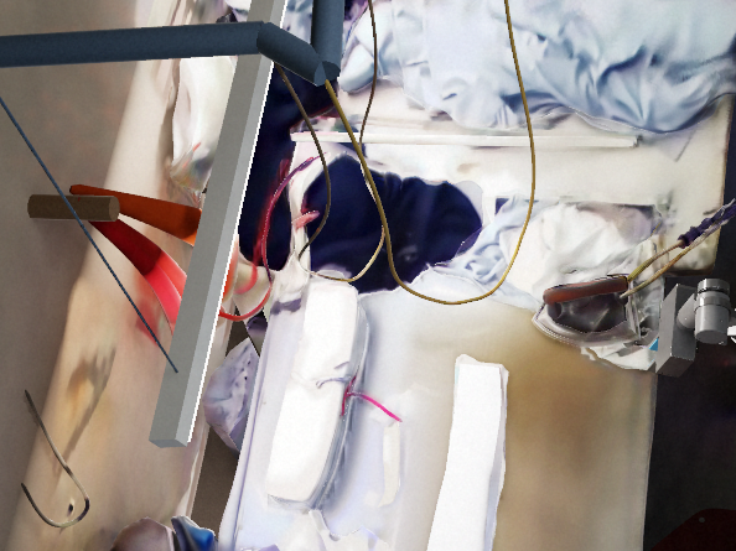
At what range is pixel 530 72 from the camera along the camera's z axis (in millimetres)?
2906

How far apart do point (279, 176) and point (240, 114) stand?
2.032 ft

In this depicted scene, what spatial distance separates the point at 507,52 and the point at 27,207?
3.891ft

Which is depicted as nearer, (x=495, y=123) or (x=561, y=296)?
(x=561, y=296)

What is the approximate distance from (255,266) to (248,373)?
222 millimetres

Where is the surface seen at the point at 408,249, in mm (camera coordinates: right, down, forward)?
(82, -53, 2790)

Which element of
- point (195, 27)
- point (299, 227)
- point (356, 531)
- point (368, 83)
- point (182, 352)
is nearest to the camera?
point (195, 27)

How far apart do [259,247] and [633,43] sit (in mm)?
883

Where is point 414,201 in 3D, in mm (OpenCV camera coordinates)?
(97, -155, 2866)

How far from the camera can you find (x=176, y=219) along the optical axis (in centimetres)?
226.8

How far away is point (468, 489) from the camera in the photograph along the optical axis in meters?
2.543

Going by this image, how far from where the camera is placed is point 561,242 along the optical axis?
2735 mm

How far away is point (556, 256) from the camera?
2.698 metres

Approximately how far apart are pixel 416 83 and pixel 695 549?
3.832ft

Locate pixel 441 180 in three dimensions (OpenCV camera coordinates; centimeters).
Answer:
(15.5, -20.0, 288.9)

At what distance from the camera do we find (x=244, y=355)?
2847 millimetres

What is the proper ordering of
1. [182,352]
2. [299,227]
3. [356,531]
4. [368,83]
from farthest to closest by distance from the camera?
[368,83]
[299,227]
[356,531]
[182,352]

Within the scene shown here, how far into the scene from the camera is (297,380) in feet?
8.659

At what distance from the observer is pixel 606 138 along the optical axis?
113.02 inches

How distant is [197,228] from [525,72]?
0.934 metres

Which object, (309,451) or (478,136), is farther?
(478,136)

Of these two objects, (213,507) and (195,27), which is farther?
(213,507)

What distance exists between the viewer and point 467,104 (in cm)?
292.8
